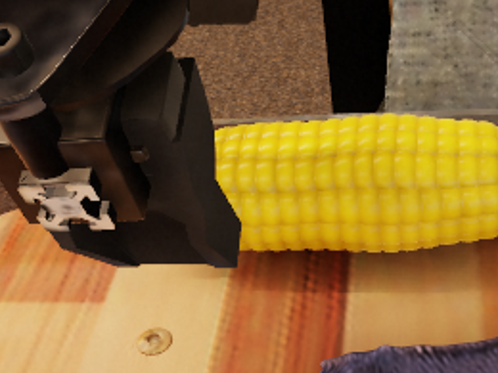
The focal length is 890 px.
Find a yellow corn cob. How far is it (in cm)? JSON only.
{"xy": [491, 182], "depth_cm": 19.5}
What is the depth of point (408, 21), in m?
0.242
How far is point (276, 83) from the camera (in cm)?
134.5
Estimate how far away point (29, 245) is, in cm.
23.8
